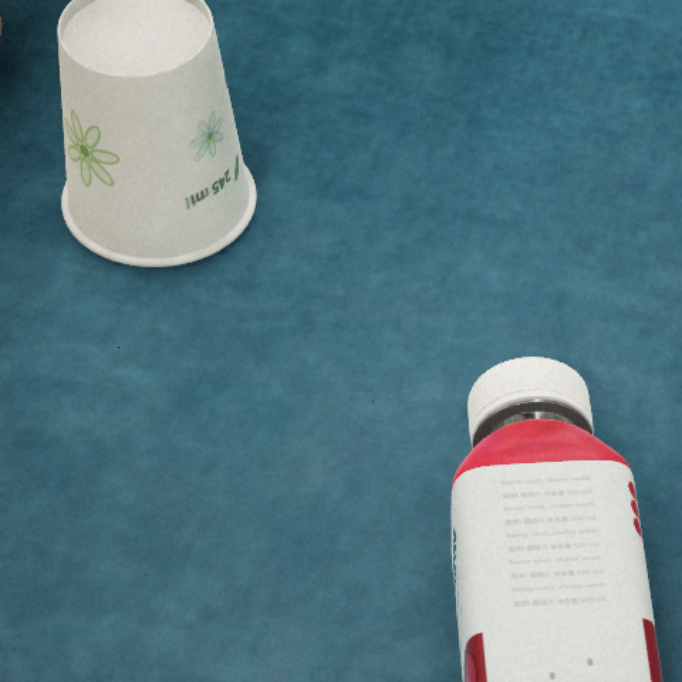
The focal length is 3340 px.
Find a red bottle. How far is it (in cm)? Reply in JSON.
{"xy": [567, 524], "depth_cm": 102.8}
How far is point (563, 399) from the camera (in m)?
1.082
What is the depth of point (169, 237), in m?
1.183
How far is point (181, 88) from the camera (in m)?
1.145
